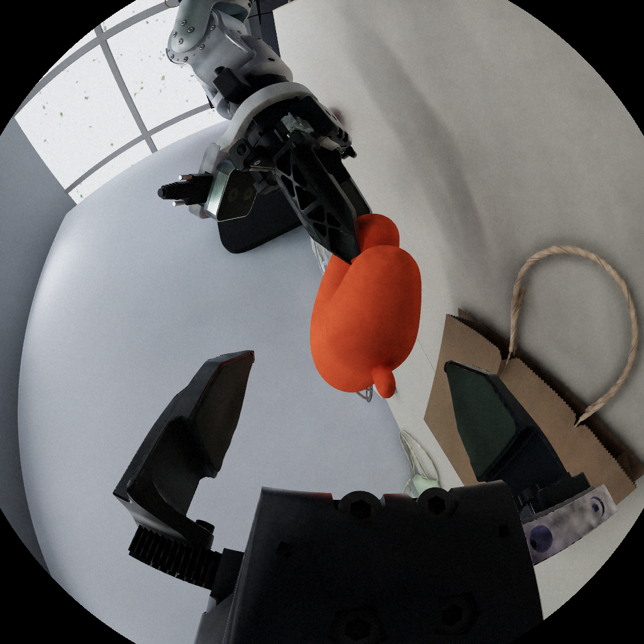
Pixel (339, 87) is at a depth of 9.0 in.
The orange plush toy at (380, 284) lies at roughly 3.8 in from the camera.
From the orange plush toy at (380, 284) to pixel (339, 87) it is 12.4 in.
In this image, the depth of pixel (181, 399) is roughly 2.4 in.
The distance from pixel (281, 68) to pixel (181, 399) is 7.7 in.
Pixel (588, 433) and pixel (410, 234) are 9.9 in apart.
Checking pixel (496, 443) against pixel (588, 433), the one with less depth is pixel (496, 443).
The camera's distance to pixel (281, 68) comes out to 4.3 in.
